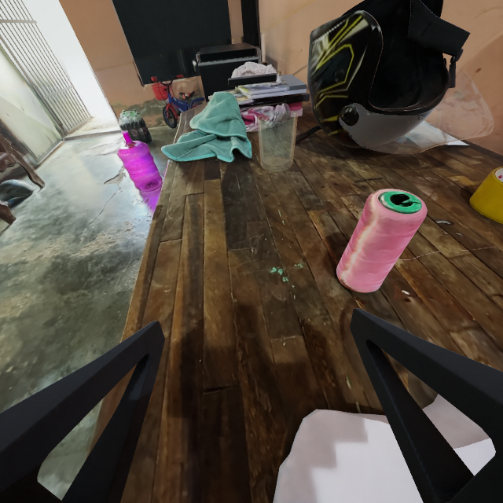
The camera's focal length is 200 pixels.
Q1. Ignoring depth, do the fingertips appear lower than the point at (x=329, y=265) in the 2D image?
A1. Yes.

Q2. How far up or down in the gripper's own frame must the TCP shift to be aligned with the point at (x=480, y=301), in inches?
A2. For the arm to point straight at the point at (x=480, y=301), its up/down shift in the gripper frame is 2.6 in down.

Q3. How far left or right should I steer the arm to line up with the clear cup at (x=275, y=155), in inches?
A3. The left/right gap between the gripper fingers and the clear cup at (x=275, y=155) measures 2.2 in right.

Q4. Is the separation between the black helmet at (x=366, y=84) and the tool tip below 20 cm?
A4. No

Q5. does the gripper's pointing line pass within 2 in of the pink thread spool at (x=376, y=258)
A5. No

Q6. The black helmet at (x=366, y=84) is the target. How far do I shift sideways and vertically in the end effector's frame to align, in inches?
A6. The sideways and vertical offset from the gripper's axis to the black helmet at (x=366, y=84) is 7.5 in right and 7.1 in up.

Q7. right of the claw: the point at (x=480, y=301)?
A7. Yes

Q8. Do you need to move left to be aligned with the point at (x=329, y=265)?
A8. No

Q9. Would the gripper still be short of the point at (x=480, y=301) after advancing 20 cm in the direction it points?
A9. No

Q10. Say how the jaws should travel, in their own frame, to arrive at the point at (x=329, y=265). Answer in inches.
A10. The fingertips will meet the point at (x=329, y=265) after a gripper-frame move of 4.2 in right, 2.1 in down and 6.1 in forward.

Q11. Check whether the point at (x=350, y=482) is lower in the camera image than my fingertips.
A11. Yes.

